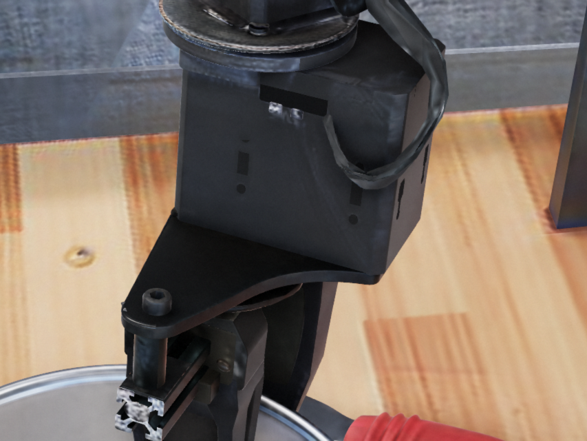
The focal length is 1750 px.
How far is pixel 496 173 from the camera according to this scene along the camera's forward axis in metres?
0.541

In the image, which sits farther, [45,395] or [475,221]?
[475,221]

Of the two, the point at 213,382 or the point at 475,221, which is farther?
the point at 475,221

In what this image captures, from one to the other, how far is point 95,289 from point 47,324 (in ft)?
0.062

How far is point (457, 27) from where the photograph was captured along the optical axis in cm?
62.4

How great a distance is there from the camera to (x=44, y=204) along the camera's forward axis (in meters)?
0.525

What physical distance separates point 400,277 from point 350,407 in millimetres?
53

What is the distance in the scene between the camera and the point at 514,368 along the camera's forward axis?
478 millimetres

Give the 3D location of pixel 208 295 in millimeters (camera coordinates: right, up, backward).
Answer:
(-17, -15, -342)

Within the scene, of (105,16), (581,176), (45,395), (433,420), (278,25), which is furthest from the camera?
(105,16)

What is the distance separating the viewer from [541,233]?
521mm

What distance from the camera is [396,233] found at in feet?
1.164

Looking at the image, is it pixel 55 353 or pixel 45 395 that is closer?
pixel 45 395

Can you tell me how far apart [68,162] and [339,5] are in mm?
221

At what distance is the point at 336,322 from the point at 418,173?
0.136 m

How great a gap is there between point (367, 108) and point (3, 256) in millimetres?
200

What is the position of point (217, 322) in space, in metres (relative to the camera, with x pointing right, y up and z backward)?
(-0.016, -0.021, -0.357)

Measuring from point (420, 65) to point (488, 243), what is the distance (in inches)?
7.07

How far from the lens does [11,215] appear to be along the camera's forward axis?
1.708 feet

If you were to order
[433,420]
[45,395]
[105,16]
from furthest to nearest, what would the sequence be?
1. [105,16]
2. [433,420]
3. [45,395]

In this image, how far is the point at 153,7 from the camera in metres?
0.598

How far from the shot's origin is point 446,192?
53.4 centimetres

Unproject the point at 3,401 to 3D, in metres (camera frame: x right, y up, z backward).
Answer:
(-0.066, -0.041, -0.398)
